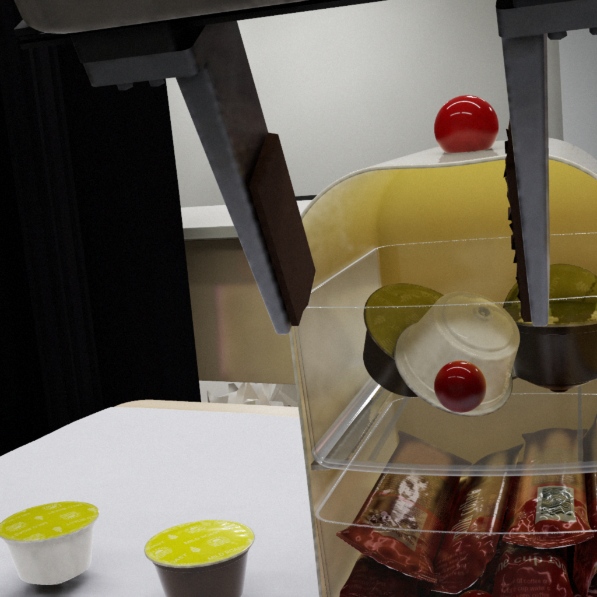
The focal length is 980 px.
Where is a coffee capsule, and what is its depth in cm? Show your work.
Pixel: (204, 569)
Edges: (148, 558), (247, 558)
Apparent size = 247 - 148 = 99 px
Physical size ≈ 4.6 cm
Depth = focal length × physical size / apparent size = 980 × 4.6 / 99 = 45.5 cm
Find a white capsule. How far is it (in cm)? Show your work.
Pixel: (56, 530)
Edges: (5, 543), (92, 543)
Apparent size = 92 - 5 = 87 px
Physical size ≈ 4.4 cm
Depth = focal length × physical size / apparent size = 980 × 4.4 / 87 = 49.6 cm
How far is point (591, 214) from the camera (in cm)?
47.5
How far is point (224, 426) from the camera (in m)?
0.780
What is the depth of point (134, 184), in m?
2.075
